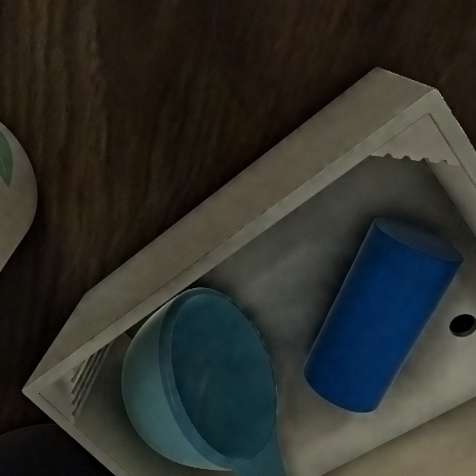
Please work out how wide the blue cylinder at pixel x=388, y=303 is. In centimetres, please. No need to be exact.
It measures about 3 cm.
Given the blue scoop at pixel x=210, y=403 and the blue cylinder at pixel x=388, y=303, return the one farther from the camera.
The blue scoop is more distant.
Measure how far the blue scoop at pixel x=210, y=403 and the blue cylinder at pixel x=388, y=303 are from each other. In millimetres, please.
It's about 79 mm.
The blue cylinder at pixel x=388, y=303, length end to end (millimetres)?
Looks like 65 mm.
